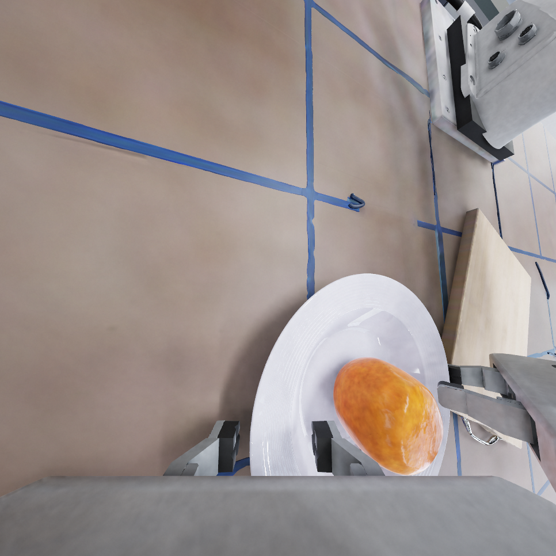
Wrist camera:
> Quick one: depth of pixel (25,503)? (in cm) Digits only.
6.1
> Is it the orange @ (395,419) or pixel (475,142) that's farther from the camera?
pixel (475,142)
> If I'm looking through this camera, how far away is pixel (170,209)? (in cm) Digits only.
13.8
> Please tell me the depth of pixel (153,237) as seen from the camera. (in cm) Digits only.
13.1
> I wonder if pixel (382,483) is further away from the camera than pixel (291,133). Reply YES or NO.
NO
> Let me check the distance from the orange @ (395,419) to pixel (382,483). (in cm) Digits only.
5.9
